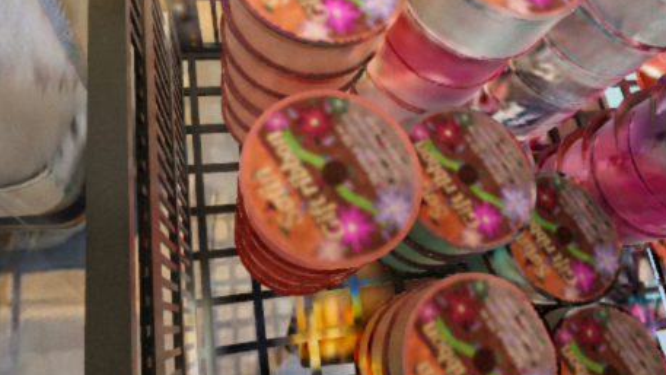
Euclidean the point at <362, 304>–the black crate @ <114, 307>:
25 cm
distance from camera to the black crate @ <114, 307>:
12 cm
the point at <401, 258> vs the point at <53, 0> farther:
The point at <53, 0>
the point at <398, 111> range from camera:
33 cm
